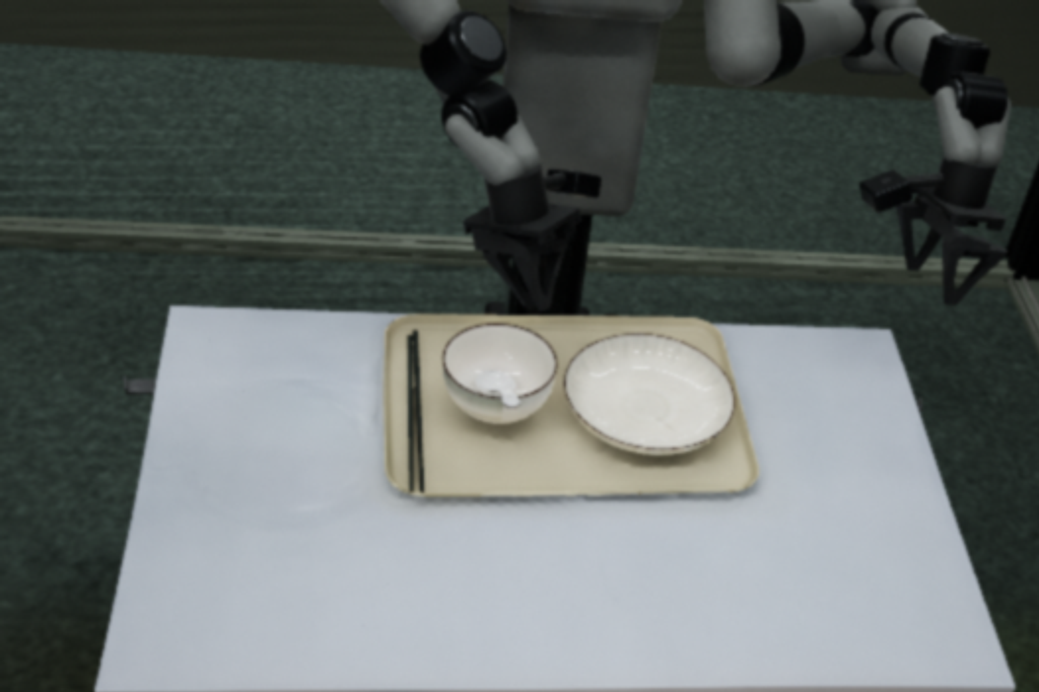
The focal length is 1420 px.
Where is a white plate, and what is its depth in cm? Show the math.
Pixel: (633, 369)
Endpoints: (566, 394), (735, 394)
Size in the image = 735 - 566 = 169 px
Actual size ≈ 18.0 cm
Depth = focal length · actual size / size in the image = 1420 · 18.0 / 169 = 151.2 cm
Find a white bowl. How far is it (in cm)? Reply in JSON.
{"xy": [539, 363], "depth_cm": 149.0}
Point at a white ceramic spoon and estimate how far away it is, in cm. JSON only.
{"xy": [491, 387], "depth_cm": 148.6}
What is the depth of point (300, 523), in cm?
134.1
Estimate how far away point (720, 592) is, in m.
1.34
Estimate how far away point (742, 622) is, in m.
1.32
